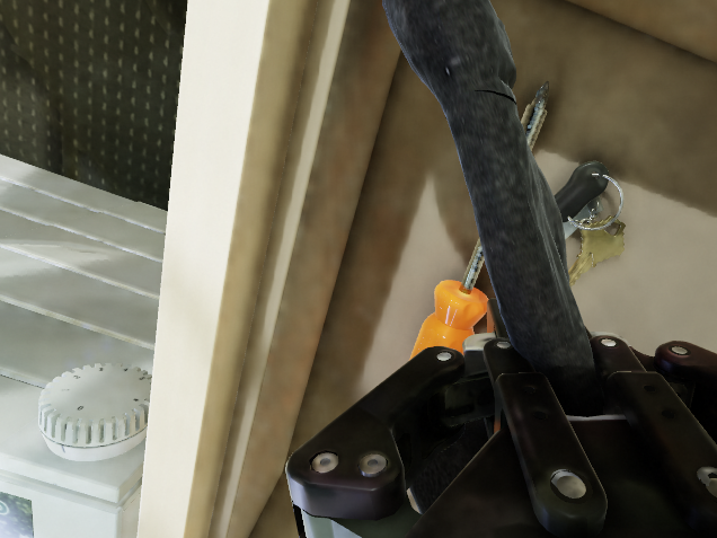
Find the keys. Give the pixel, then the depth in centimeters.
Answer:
[580, 185], 18.8 centimeters

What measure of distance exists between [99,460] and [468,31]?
0.318m

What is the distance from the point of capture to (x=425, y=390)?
4.10 inches

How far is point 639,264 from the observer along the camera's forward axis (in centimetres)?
20.1

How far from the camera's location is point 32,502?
28.7cm

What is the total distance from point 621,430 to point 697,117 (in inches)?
6.87

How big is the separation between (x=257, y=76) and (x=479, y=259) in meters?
0.132

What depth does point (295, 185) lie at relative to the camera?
13.7cm

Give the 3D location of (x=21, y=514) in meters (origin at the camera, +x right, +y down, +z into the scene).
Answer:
(-0.198, 0.151, 0.292)

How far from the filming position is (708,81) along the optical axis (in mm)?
170

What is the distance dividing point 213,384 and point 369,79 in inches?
4.77

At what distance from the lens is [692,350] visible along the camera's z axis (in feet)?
0.334

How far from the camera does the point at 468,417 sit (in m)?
0.118

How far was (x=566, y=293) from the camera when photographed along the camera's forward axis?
0.110 m

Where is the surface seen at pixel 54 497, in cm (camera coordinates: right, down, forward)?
(-17.3, 13.7, 28.1)

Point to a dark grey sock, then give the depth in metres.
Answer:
[467, 27], 0.092 metres

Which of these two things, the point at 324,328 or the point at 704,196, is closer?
the point at 704,196

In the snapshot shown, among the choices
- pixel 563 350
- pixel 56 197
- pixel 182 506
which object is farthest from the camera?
pixel 56 197

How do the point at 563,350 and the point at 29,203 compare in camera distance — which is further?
the point at 29,203
